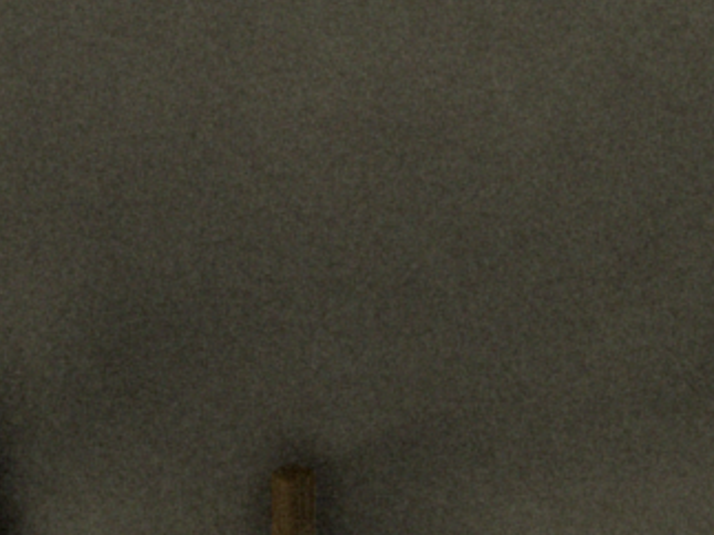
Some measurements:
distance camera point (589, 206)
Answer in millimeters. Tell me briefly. Estimated at 100 mm.
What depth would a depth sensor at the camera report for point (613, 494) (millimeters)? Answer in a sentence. The depth is 106 mm.
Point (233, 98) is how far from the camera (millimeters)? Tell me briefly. About 91 mm from the camera.
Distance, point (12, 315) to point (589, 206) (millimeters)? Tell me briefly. Estimated: 96 mm.
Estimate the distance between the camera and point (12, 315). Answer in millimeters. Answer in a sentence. I'd say 90 mm.
